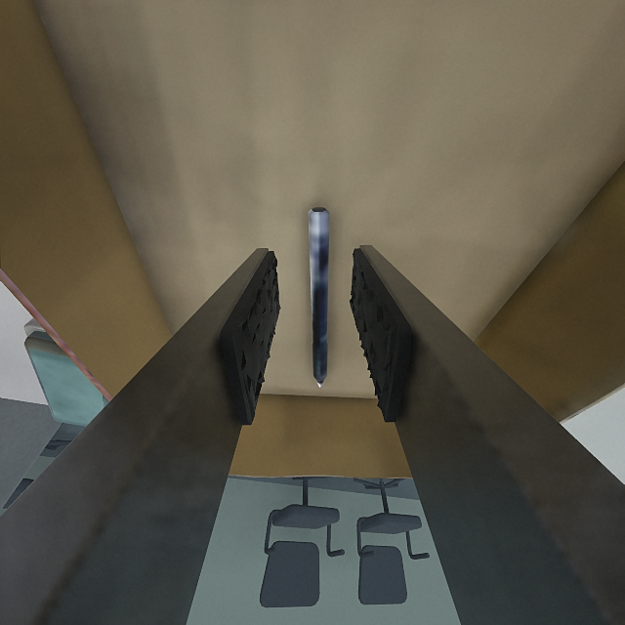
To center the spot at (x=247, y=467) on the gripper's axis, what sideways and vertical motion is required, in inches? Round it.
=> To center the spot at (x=247, y=467) on the tool axis, the gripper moves 2 inches left and 6 inches down.
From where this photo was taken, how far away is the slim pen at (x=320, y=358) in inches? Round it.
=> 7 inches.
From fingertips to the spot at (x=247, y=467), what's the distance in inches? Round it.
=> 7 inches.
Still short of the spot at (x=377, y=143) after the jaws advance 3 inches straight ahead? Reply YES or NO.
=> NO.
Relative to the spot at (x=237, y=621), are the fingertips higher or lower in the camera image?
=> In the camera image, the fingertips appear higher than the spot at (x=237, y=621).
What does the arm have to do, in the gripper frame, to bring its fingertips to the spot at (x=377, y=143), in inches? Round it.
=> You'd move 1 inch right, 2 inches up and 2 inches forward.
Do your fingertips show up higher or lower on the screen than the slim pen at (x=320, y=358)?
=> In the 2D image, the fingertips appear higher than the slim pen at (x=320, y=358).
